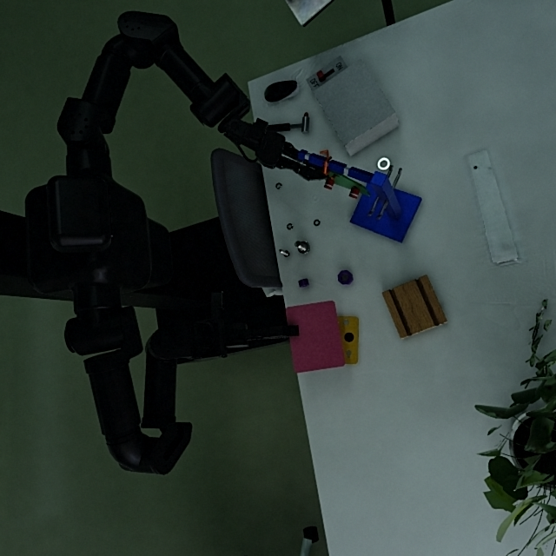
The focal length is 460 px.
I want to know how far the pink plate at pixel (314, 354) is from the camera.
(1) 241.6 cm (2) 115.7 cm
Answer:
2
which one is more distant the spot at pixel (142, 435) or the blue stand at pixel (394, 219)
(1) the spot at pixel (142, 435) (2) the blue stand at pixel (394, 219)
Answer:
2
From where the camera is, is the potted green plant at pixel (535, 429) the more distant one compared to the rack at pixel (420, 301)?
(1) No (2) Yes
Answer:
1
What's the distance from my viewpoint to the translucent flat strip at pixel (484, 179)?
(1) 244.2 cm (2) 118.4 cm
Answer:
2
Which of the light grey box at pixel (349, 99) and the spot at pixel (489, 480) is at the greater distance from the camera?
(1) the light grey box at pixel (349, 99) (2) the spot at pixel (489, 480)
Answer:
1
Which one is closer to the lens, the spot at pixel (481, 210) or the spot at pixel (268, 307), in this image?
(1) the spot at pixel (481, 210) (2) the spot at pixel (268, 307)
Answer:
1
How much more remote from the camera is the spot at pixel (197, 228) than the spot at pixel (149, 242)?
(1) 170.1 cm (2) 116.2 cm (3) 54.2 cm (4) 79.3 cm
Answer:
4
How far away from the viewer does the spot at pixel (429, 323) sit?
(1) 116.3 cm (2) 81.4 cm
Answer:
1
